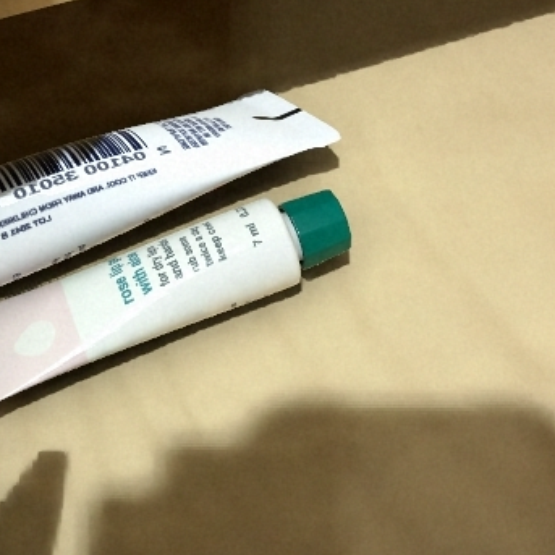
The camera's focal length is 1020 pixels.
What is the true 3D distance from point 107,99 to point 539,450? A rough figure will do. 0.10 metres
What is the true 3D distance from point 55,406 to point 156,337? A rough figure will do. 0.02 metres
What is the true 3D distance from point 217,285 to point 123,127? A rough figure will do. 0.05 metres
What distance is point 107,99 from the camera at? A rough figure will do. 0.19 metres
For this image, determine the depth of point 156,337. A rough figure will do. 0.16 metres
How far off is point 217,285 from whoever took this picture? A rough figure will do. 0.15 metres
